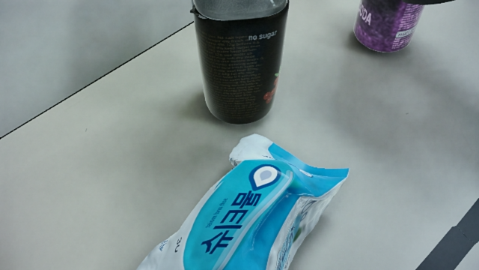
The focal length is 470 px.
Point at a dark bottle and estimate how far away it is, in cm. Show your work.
Position in the image: (239, 67)
Opposite edges: (199, 62), (282, 62)
Size in the image = 282 − 199 = 83 px
Actual size ≈ 6.2 cm
Depth = focal length × actual size / size in the image = 470 × 6.2 / 83 = 35.1 cm
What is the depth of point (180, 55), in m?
0.446
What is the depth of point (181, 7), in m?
0.451
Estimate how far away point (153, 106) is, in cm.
40.9
